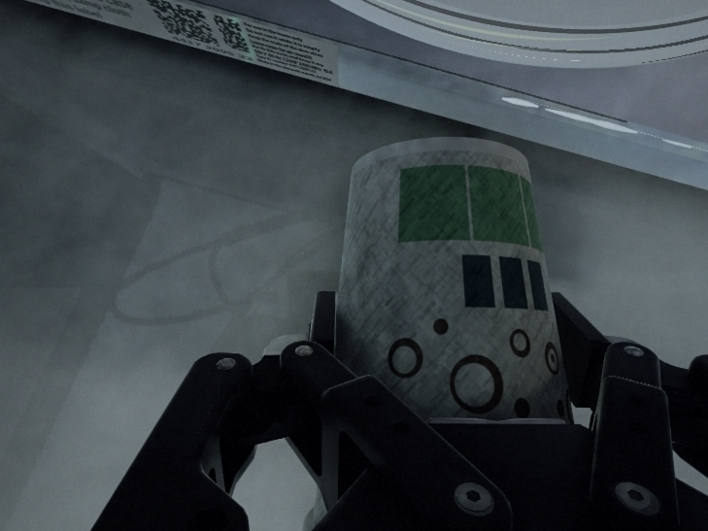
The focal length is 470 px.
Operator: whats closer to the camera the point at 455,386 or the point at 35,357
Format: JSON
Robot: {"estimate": "point at 455,386"}
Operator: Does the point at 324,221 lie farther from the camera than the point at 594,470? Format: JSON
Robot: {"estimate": true}
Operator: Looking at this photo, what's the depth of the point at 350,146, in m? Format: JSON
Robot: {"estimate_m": 0.192}
